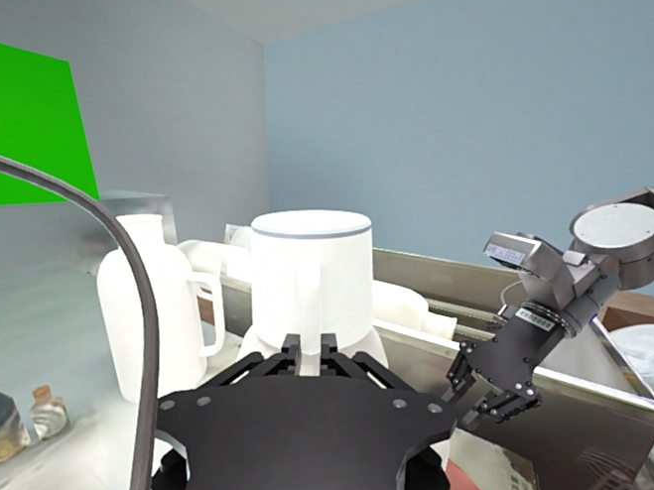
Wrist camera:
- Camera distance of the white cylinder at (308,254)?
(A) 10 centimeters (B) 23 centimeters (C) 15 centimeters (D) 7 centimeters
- C
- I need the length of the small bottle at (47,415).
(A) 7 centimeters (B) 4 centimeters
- A
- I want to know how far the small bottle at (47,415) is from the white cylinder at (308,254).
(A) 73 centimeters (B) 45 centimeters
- B
